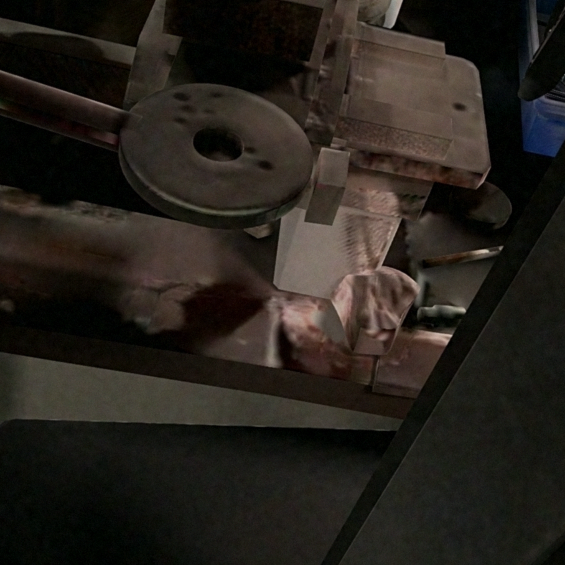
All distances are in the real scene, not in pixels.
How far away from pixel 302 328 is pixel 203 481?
0.301 metres

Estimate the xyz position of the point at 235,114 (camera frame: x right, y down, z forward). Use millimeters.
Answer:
(-25, -90, 459)

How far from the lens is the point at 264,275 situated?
68.5 cm

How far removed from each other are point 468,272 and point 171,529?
0.384 m

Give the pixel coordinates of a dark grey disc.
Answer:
[176, 144]

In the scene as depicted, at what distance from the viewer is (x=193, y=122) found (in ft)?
1.470

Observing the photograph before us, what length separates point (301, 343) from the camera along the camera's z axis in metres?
0.648

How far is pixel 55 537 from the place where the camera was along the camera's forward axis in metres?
0.816

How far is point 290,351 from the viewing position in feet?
2.103

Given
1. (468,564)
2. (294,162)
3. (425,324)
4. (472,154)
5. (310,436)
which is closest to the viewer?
(468,564)

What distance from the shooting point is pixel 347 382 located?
637 millimetres

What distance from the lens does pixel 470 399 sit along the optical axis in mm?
259

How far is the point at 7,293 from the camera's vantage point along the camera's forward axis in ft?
2.044

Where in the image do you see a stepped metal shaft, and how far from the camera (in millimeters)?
(446, 320), 671 millimeters

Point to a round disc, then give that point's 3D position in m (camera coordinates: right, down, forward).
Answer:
(477,202), at (0.175, -0.072, 0.774)

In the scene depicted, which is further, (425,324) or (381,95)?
(425,324)

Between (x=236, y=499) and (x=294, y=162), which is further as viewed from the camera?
(x=236, y=499)

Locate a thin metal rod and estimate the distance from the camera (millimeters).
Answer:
(481, 252), 741 millimeters

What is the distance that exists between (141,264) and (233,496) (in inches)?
12.71

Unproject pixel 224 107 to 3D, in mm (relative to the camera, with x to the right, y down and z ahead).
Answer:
(-31, -94, 461)

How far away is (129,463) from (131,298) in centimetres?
29.9
